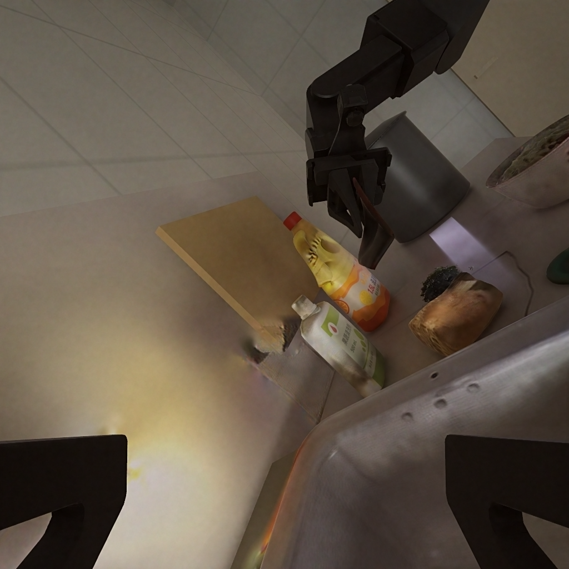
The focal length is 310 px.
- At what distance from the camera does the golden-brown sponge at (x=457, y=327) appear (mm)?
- It's roughly 347 millimetres from the lens.
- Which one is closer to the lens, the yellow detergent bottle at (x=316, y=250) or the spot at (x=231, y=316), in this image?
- The spot at (x=231, y=316) is the nearer one.
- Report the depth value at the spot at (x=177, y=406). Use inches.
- The depth is 14.7 inches.
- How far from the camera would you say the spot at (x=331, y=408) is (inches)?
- Estimated at 20.1 inches.
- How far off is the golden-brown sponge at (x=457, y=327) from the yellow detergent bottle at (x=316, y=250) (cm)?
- My estimate is 34.2 centimetres.
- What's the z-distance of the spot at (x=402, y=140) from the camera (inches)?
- It's roughly 32.2 inches from the lens.
